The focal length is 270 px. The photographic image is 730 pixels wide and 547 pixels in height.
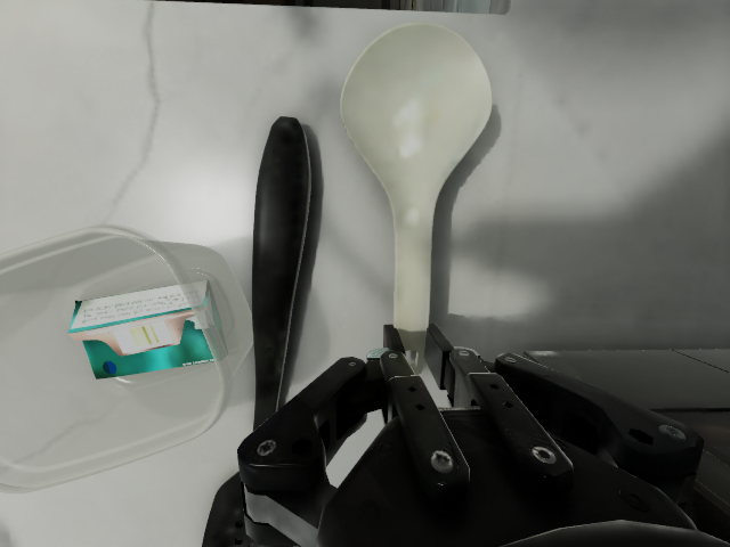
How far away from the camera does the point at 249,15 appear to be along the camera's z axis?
163 millimetres

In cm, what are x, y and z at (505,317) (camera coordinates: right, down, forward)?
(10.4, 3.2, 19.7)

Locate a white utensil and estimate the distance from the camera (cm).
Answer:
(395, 122), 15.2 cm

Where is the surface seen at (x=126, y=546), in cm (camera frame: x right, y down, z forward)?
(-20.3, 23.3, 22.7)

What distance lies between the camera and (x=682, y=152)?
179 mm

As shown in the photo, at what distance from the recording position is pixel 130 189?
17.9cm

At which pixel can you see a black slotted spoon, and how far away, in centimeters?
(274, 260), 16.9 centimeters

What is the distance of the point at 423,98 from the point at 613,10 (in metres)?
0.139

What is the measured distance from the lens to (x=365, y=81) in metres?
0.139

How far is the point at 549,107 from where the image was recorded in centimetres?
17.3

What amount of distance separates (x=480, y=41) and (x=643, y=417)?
20.8 centimetres

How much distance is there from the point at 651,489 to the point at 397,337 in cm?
9.6

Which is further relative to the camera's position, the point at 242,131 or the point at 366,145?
the point at 242,131

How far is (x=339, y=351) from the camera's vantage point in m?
0.200

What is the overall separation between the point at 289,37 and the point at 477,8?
212 millimetres

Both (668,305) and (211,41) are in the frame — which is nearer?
(211,41)

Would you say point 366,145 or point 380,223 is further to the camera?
point 380,223

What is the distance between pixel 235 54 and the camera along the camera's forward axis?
166 mm

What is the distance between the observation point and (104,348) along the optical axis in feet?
0.597
